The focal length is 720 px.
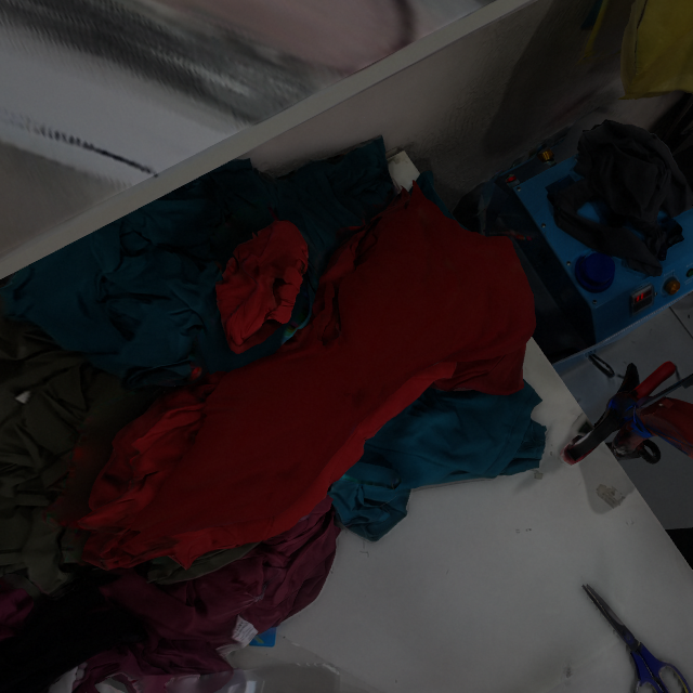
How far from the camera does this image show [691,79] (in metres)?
1.047

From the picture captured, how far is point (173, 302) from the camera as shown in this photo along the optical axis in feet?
2.773

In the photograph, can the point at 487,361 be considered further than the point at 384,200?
No

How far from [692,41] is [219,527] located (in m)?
0.879

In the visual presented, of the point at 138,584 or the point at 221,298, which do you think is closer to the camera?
the point at 221,298

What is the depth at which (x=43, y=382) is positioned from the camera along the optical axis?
88.4 centimetres

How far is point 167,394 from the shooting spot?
870mm

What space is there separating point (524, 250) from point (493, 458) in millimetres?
641

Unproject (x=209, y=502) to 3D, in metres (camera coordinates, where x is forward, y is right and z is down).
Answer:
(0.801, -0.153, 0.175)

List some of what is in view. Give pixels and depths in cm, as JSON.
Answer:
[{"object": "small red garment", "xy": [255, 264], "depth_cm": 84.1}, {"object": "dark grey cloth", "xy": [606, 196], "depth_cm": 137.0}, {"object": "blue handled scissors", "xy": [644, 662], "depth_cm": 94.3}]

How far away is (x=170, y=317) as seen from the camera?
84.2 cm

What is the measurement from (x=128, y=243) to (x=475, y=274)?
16.57 inches

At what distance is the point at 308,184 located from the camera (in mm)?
1035

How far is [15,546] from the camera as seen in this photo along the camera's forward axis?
2.876 feet

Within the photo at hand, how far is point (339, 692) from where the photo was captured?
926mm

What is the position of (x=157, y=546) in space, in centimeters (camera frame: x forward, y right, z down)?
(83.0, -21.8, 23.1)

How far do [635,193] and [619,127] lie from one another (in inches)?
6.42

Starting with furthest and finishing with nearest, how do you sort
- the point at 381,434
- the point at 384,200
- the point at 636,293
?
the point at 636,293, the point at 384,200, the point at 381,434
